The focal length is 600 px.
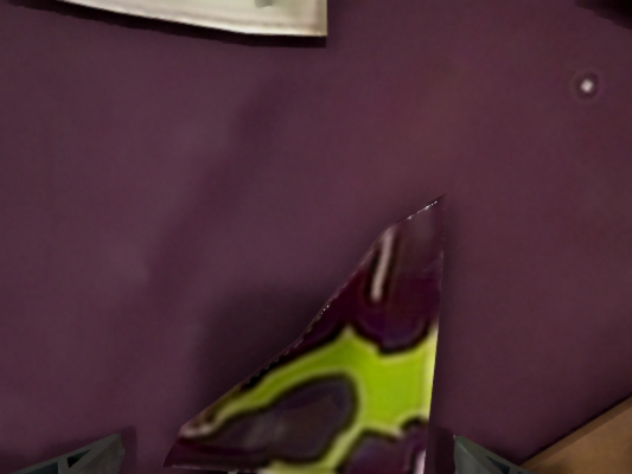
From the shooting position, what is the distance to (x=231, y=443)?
0.396 ft

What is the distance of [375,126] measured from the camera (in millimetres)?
119

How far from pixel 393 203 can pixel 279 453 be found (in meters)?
0.06

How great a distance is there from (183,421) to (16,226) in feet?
0.17

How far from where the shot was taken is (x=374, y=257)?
0.385 feet

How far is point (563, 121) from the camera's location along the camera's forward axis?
0.12 m

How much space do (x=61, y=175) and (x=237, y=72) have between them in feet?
0.13

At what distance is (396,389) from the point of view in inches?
4.76

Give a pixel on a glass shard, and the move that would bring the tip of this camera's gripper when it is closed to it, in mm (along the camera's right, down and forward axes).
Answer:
(311,402), offset (4, -14, 2)

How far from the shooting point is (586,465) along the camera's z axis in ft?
0.41

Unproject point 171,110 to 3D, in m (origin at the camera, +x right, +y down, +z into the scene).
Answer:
(-0.028, -0.025, 0.118)

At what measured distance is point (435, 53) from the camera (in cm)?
11.8

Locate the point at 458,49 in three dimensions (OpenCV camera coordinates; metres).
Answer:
(0.028, -0.036, 0.118)

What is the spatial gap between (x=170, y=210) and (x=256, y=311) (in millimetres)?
27

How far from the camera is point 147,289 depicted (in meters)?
0.12
